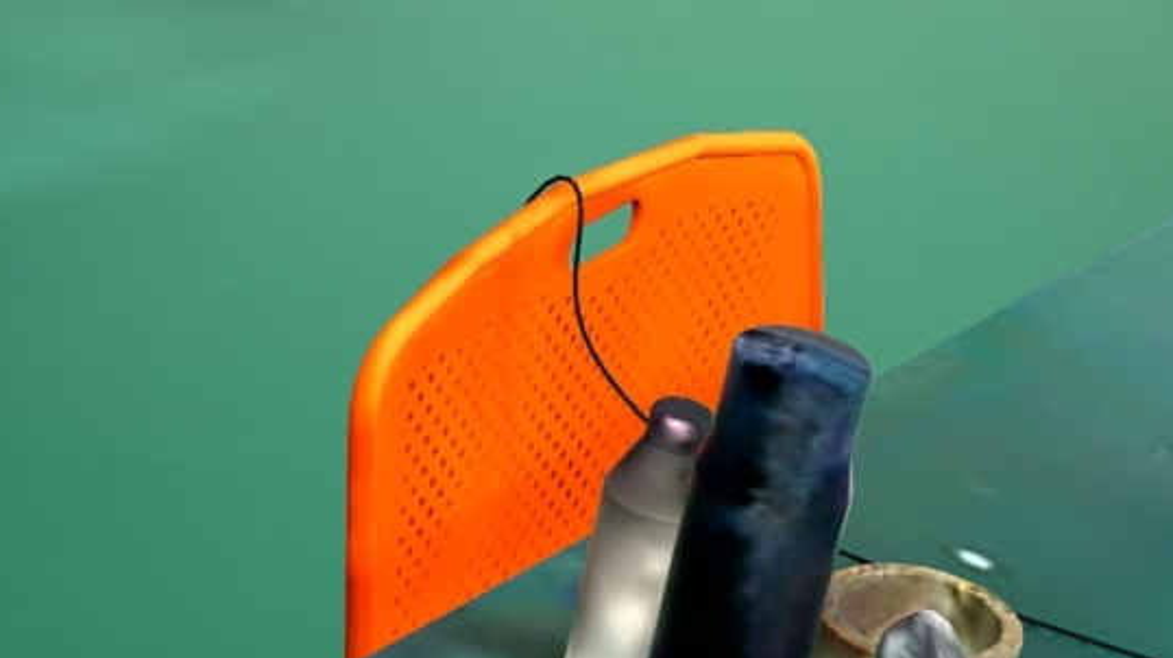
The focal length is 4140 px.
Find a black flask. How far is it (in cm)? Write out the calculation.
Position in the image: (783, 432)
Edge pixels: (671, 557), (826, 596)
Size in the image = sqrt((826 - 671)**2 + (596 - 557)**2) = 160 px
Actual size ~ 6.5 cm
Distance from the camera = focal length * actual size / size in the image = 4140 * 6.5 / 160 = 168.2 cm
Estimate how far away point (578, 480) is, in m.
2.107
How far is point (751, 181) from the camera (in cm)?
218.9
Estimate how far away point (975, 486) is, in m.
2.069
